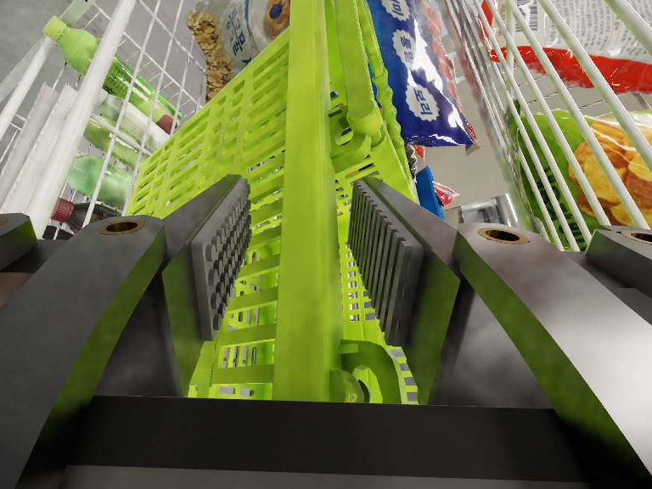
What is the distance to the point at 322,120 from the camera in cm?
10.9

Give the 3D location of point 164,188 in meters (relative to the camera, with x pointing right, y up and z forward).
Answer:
(-0.105, 0.036, 0.188)

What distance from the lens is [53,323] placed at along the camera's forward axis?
22 millimetres

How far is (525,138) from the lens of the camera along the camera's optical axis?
21.6 cm

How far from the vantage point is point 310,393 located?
2.57 inches

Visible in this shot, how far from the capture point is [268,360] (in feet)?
1.06

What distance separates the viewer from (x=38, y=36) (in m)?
0.76

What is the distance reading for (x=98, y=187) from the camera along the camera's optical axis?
0.688ft

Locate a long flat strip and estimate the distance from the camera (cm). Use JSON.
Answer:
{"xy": [36, 122], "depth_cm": 39.9}

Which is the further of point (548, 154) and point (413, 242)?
point (548, 154)

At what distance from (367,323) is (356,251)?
0.23 meters

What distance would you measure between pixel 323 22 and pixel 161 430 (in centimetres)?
17.2

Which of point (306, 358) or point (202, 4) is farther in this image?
point (202, 4)

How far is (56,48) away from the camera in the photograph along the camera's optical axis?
0.80 metres

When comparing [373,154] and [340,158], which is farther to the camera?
[373,154]

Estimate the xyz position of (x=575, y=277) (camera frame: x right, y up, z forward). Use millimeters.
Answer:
(25, -3, 36)

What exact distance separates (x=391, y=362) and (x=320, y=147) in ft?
0.22

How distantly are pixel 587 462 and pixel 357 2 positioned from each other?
0.23 meters
